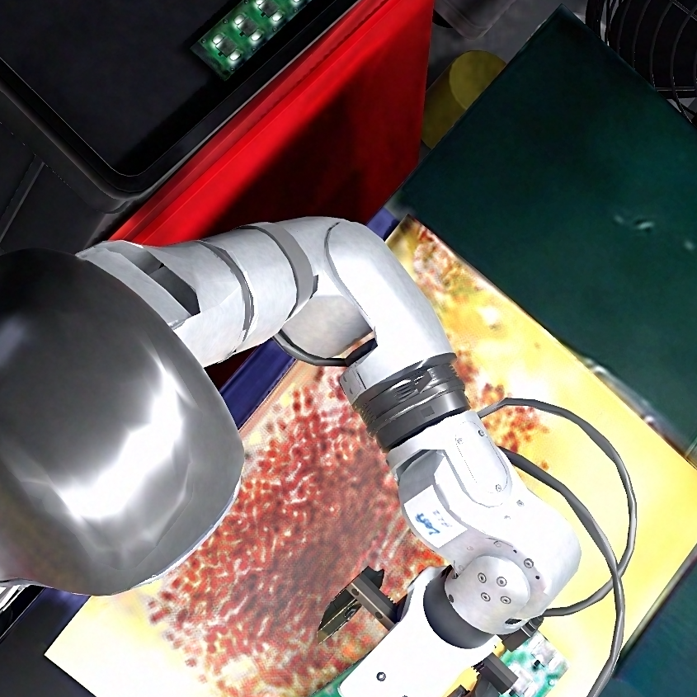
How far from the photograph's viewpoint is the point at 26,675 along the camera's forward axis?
1334 millimetres

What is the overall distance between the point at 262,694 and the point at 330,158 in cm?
84.9

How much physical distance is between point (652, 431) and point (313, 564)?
294mm

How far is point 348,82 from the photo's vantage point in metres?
2.054

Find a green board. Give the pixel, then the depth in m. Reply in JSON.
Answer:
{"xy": [250, 12], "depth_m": 1.808}

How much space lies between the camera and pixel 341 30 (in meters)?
2.020

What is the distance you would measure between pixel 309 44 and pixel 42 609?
620mm

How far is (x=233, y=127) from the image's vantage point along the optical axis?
6.349 ft

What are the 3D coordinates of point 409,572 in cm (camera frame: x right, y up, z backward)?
(4.2, -15.5, -144.5)

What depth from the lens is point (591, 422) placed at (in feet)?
5.031

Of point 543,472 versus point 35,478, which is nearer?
point 35,478

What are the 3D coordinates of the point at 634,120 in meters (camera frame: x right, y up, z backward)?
(0.227, 0.181, -1.660)

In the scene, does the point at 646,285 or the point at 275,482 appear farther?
the point at 646,285

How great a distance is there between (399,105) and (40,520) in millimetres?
1439

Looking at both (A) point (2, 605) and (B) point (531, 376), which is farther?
(B) point (531, 376)

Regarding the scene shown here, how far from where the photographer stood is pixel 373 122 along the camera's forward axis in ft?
7.085

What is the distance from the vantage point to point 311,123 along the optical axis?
203.2 cm

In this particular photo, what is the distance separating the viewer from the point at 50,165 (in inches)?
67.72
